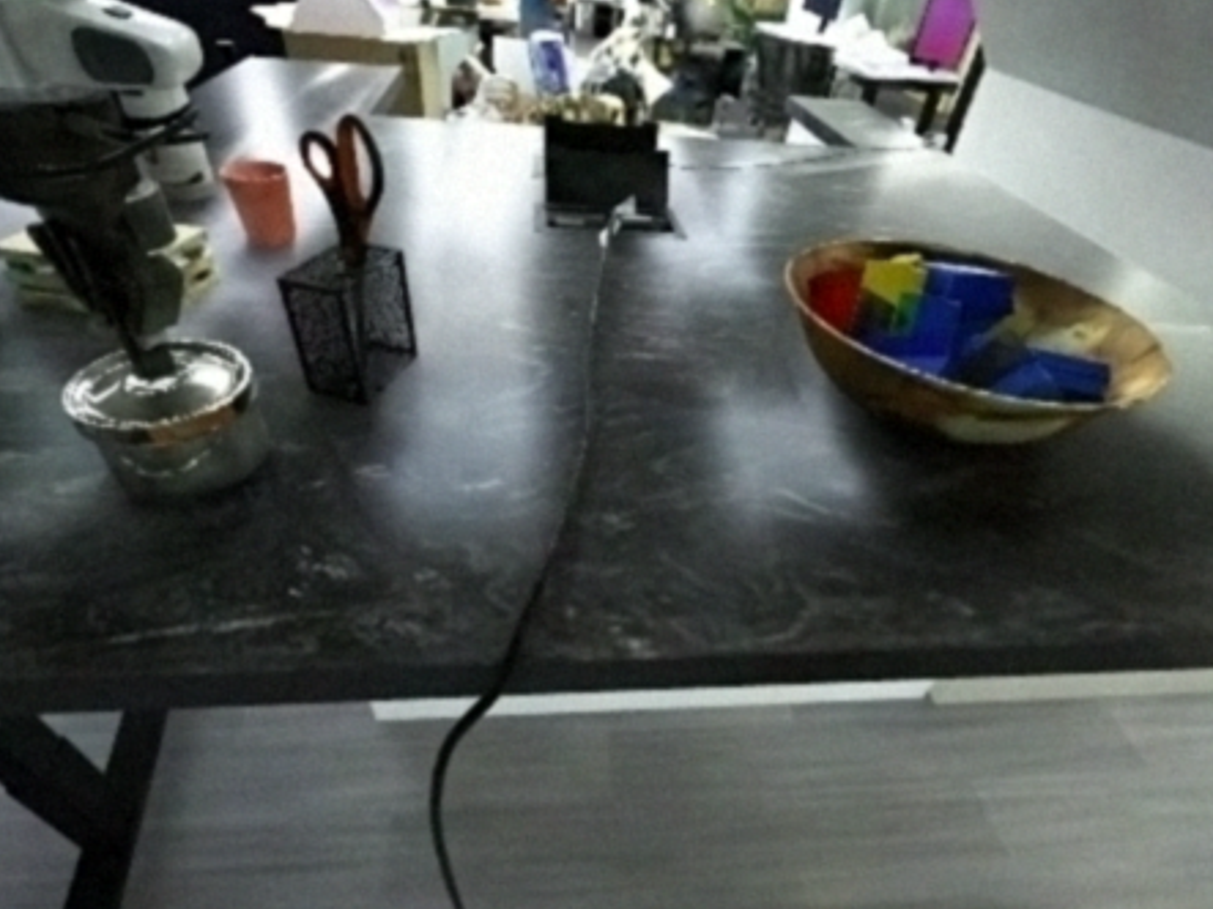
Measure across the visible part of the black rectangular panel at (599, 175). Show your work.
Physical size ~ 19.4 cm
Endpoints: (545, 173), (667, 179)
Size in pixels = sqrt((667 - 545)**2 + (179 - 173)**2) = 122 px
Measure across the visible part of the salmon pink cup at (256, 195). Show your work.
Physical size ~ 10.8 cm
Endpoints: (252, 161), (263, 245)
Size in pixels = sqrt((263 - 252)**2 + (245 - 161)**2) = 85 px
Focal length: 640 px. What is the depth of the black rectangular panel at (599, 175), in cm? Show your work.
Depth = focal length * physical size / size in pixels = 640 * 19.4 / 122 = 101.8 cm
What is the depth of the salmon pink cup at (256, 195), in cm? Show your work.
Depth = focal length * physical size / size in pixels = 640 * 10.8 / 85 = 81.3 cm
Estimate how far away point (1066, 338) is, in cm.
68.3
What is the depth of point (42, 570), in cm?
42.3
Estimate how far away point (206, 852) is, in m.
1.179
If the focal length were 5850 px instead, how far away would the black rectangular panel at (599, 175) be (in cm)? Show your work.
Depth = focal length * physical size / size in pixels = 5850 * 19.4 / 122 = 930.2 cm
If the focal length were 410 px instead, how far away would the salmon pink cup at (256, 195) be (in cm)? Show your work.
Depth = focal length * physical size / size in pixels = 410 * 10.8 / 85 = 52.1 cm
